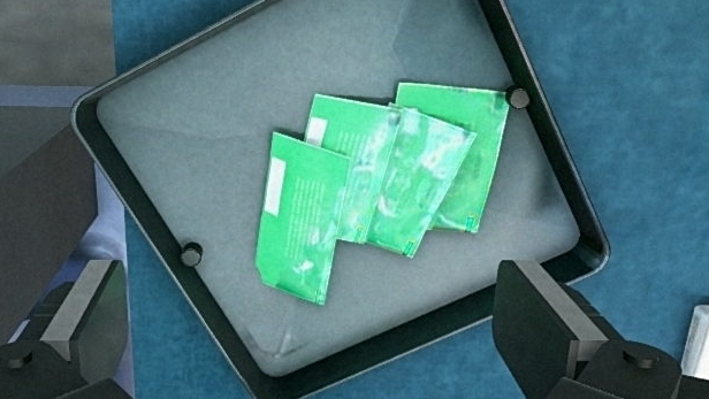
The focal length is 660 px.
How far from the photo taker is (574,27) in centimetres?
45.6

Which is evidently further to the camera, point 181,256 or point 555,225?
point 555,225

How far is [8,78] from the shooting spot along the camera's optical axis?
1116 mm

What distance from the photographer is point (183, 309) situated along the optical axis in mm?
500

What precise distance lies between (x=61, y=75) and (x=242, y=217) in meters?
0.82

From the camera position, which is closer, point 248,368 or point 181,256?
point 181,256

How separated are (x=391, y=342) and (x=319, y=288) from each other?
68 millimetres

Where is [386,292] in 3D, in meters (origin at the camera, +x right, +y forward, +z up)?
(0.022, 0.506, -0.069)

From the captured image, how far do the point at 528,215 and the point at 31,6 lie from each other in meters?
0.96

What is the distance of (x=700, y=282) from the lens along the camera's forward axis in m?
0.53

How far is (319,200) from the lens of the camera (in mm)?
465

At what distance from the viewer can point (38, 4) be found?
107.9cm

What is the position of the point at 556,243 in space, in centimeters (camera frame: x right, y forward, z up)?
(14.3, 50.3, -3.1)

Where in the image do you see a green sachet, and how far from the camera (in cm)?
[311,177], 45.8 cm

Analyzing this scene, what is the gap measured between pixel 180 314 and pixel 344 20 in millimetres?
251

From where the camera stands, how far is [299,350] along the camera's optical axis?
515 millimetres

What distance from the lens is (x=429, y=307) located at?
0.51 meters

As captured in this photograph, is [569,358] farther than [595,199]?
No

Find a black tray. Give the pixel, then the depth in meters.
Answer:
[350, 17], 0.433 meters
